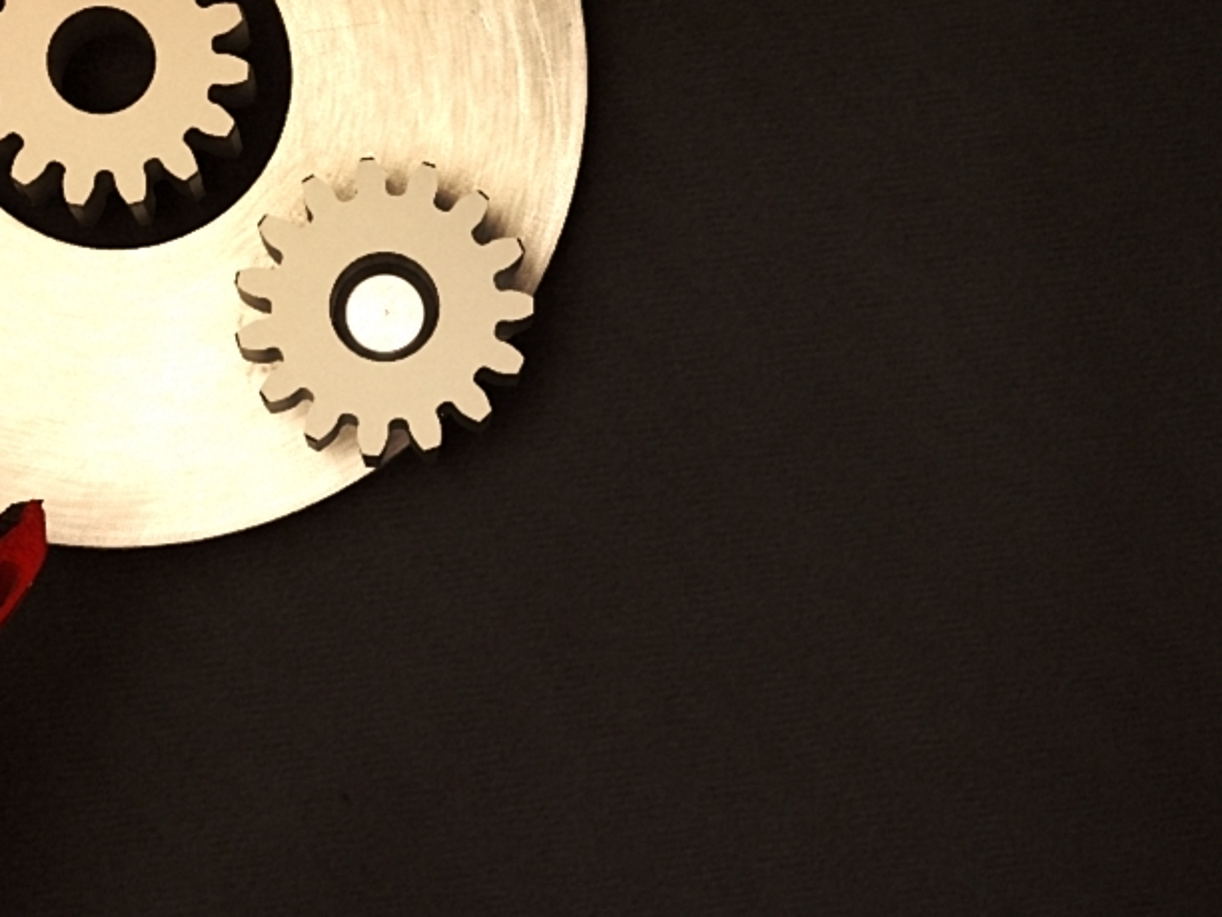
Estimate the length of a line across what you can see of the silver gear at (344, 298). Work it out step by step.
Physical size ≈ 4.0 cm
Opposite edges: (244, 267), (518, 352)
Apparent size = √((518 - 244)² + (352 - 267)²) = 287 px
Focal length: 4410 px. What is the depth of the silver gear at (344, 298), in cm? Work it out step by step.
Depth = focal length · physical size / apparent size = 4410 · 4.0 / 287 = 61.5 cm
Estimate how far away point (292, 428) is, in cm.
63.9
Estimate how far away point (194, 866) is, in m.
0.641
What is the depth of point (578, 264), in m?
0.651
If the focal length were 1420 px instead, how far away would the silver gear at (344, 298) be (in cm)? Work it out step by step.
Depth = focal length · physical size / apparent size = 1420 · 4.0 / 287 = 19.8 cm
